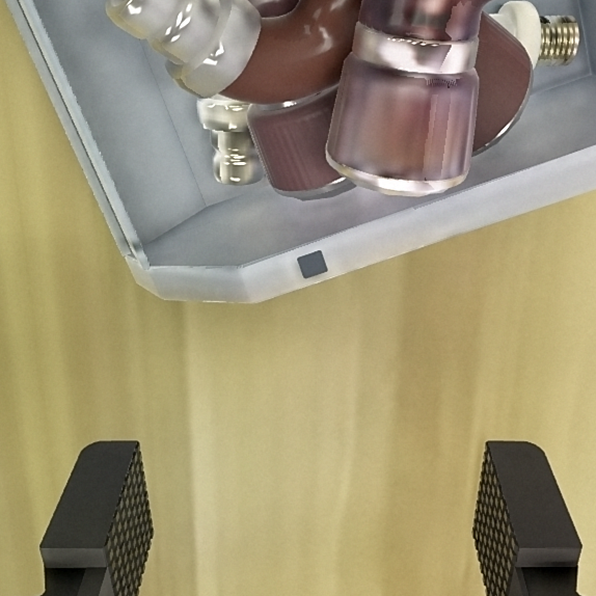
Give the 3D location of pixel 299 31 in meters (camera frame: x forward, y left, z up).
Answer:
(0.162, 0.000, 0.062)

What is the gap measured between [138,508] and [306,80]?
10.8 cm

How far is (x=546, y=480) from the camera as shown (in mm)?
91

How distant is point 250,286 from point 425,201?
0.049 meters

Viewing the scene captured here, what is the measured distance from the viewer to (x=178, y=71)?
0.158 m

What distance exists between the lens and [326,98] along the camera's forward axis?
7.30 inches

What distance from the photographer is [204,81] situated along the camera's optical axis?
0.156 m

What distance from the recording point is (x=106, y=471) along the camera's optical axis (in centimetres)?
9.4

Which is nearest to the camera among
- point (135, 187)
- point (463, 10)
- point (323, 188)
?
point (463, 10)

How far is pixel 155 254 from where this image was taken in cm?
21.2

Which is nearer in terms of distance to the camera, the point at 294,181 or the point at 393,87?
the point at 393,87

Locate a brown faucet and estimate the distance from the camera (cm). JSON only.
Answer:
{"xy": [235, 64], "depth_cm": 15.3}

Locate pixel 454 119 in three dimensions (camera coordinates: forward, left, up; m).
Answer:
(0.148, -0.033, 0.038)

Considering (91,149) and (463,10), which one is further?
(91,149)

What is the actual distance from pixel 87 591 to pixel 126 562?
11mm

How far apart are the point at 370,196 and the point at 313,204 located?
0.020m

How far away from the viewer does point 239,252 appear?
0.613 feet

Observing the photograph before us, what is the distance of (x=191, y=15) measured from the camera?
0.147 m
